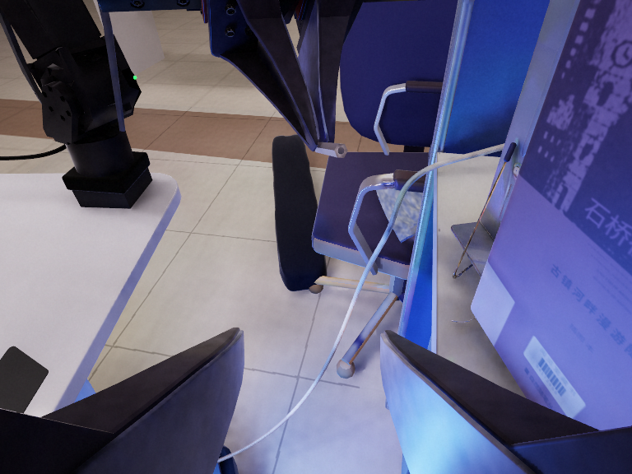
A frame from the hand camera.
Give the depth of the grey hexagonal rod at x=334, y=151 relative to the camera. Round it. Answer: 15 centimeters.
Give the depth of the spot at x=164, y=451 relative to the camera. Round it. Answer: 6 centimeters.
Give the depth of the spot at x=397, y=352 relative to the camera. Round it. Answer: 9 centimeters.
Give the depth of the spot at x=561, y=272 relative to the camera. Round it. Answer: 19 centimeters.
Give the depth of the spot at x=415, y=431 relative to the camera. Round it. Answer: 8 centimeters.
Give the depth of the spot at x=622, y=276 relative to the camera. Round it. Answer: 15 centimeters.
